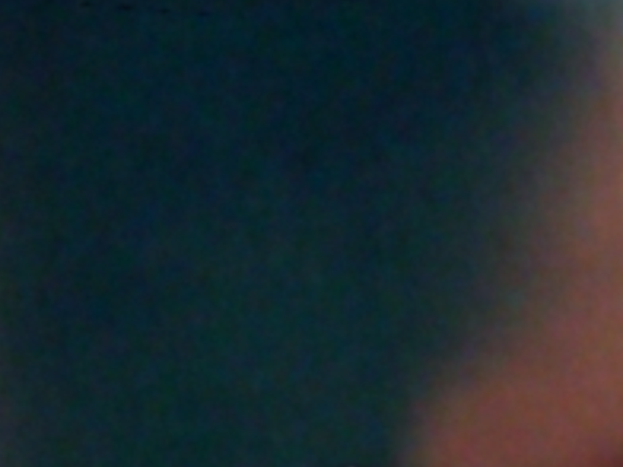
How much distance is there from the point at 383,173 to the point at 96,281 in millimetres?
40

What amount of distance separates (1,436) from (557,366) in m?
0.072

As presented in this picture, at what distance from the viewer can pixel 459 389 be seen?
19.7cm

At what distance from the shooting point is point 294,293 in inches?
7.57

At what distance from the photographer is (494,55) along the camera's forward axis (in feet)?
0.686

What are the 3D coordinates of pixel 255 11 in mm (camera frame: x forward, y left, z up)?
(199, 7, 28)

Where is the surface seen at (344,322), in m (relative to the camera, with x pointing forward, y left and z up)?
(0.194, -0.004, -0.011)

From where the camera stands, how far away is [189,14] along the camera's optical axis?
196 mm

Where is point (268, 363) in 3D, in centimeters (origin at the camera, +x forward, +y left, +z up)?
(18.9, 0.5, -1.6)

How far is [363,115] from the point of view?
0.201 m

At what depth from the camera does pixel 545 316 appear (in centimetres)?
20.3

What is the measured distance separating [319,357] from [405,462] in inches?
0.67

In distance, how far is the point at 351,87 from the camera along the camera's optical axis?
0.201 meters

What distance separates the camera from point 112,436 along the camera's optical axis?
18.1 cm

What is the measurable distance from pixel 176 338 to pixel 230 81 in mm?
34

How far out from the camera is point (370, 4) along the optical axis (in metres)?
0.204

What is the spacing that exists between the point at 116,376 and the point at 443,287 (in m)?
0.044
